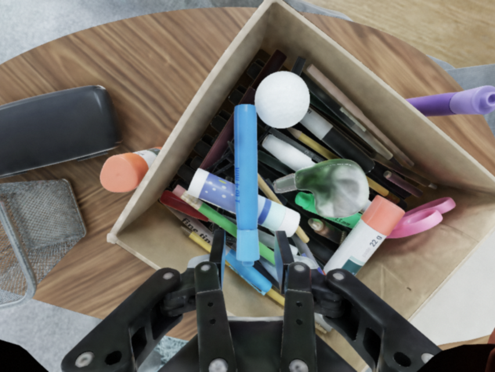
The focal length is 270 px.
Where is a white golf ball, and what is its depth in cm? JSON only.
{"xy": [281, 102], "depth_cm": 19.5}
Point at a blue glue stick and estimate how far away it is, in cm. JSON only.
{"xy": [219, 193], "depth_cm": 21.7}
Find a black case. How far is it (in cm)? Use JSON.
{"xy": [70, 118], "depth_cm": 25.2}
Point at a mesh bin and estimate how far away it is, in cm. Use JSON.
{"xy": [29, 209], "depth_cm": 30.3}
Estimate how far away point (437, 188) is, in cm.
27.2
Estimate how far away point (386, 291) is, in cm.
24.9
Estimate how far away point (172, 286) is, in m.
0.132
